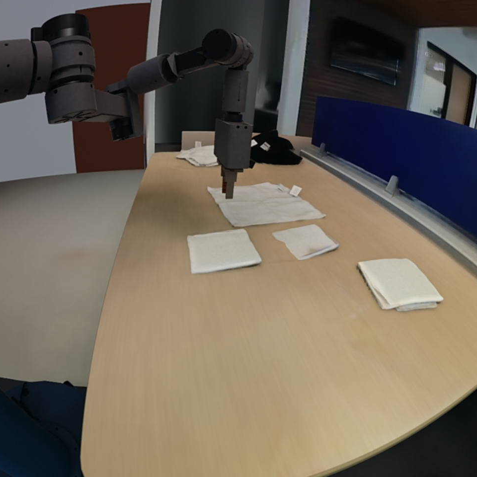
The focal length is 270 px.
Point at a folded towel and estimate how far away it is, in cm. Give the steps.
Pixel: (222, 246)
Edge pixels: (189, 255), (254, 246)
Size in pixels = sqrt((254 - 189)**2 + (255 - 246)**2) = 66 px
True size ~ 14.2 cm
Distance = focal length * true size / size in pixels = 270 * 14.2 / 66 = 58.1 cm
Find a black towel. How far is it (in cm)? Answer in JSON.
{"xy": [269, 151], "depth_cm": 134.2}
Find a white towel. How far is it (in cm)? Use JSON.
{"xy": [276, 200], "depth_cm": 88.4}
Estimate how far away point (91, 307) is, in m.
1.295
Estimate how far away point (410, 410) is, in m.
0.268
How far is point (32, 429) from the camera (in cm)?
34.8
